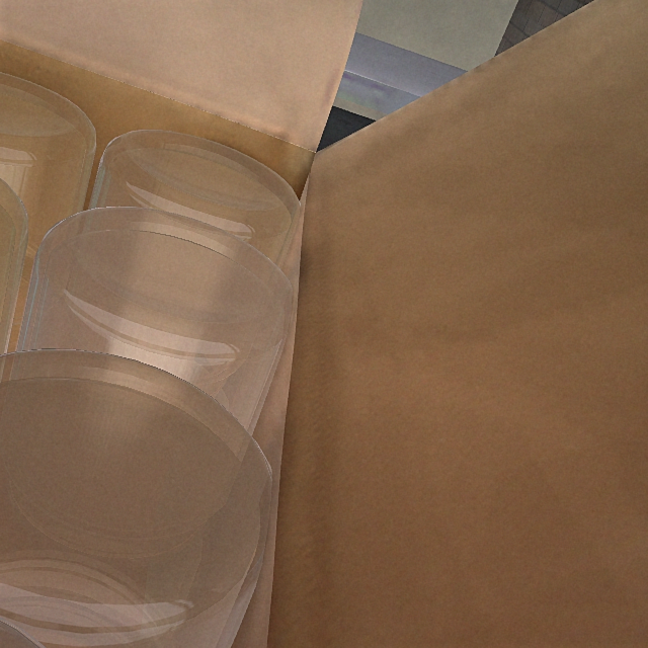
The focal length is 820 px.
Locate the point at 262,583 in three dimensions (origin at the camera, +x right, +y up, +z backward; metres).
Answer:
(-0.008, -0.036, -0.114)

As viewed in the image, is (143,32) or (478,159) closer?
(478,159)

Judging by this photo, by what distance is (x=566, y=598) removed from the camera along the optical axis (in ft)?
0.267

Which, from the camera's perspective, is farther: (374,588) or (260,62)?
(260,62)

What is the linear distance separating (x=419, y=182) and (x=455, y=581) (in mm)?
121

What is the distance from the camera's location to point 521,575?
8.7cm

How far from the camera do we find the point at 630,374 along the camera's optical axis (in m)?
0.105

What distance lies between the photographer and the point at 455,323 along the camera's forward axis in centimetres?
13.6

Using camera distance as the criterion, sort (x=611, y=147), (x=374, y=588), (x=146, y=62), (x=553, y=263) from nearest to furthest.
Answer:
(x=374, y=588)
(x=553, y=263)
(x=611, y=147)
(x=146, y=62)

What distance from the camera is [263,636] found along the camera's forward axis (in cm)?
10.1

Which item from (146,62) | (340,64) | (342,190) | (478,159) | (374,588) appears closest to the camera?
(374,588)

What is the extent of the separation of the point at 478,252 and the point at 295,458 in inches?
2.13

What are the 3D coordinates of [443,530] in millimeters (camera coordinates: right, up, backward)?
(14, -25, -98)

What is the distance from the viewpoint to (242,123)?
26.4 centimetres

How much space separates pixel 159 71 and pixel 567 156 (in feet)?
0.479

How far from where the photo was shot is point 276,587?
0.341ft

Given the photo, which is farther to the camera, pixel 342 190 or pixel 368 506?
pixel 342 190

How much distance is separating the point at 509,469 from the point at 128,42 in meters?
0.212

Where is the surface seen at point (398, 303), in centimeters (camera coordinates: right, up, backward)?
(1.4, 0.4, -15.1)

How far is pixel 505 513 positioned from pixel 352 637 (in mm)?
22

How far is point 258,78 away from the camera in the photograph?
271 mm

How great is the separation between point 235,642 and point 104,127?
18.6 cm

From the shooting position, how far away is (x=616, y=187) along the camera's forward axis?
148 millimetres
